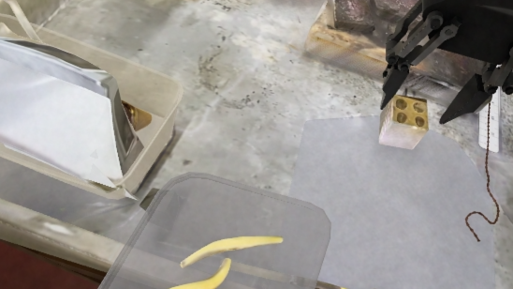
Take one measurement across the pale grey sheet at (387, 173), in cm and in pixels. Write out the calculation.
Physical size ~ 20.6 cm
Edge pixels: (300, 144), (493, 210)
Size in the image = sqrt((493 - 300)**2 + (210 - 144)**2) = 204 px
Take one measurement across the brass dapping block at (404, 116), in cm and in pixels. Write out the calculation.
Physical size ~ 5.2 cm
Edge pixels: (400, 147), (408, 96)
Size in the image = sqrt((408 - 400)**2 + (147 - 96)**2) = 52 px
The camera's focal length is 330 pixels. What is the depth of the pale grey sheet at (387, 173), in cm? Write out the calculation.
Distance from the camera = focal length * physical size / size in the image = 330 * 20.6 / 204 = 33.3 cm
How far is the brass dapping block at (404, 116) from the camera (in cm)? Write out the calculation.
Distance from the camera = focal length * physical size / size in the image = 330 * 5.2 / 52 = 33.0 cm
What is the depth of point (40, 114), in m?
0.206
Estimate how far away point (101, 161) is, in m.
0.225
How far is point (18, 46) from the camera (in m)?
0.217
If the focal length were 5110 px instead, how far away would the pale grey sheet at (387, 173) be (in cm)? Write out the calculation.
Distance from the camera = focal length * physical size / size in the image = 5110 * 20.6 / 204 = 516.0 cm
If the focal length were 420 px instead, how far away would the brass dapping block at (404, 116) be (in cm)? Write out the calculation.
Distance from the camera = focal length * physical size / size in the image = 420 * 5.2 / 52 = 42.0 cm
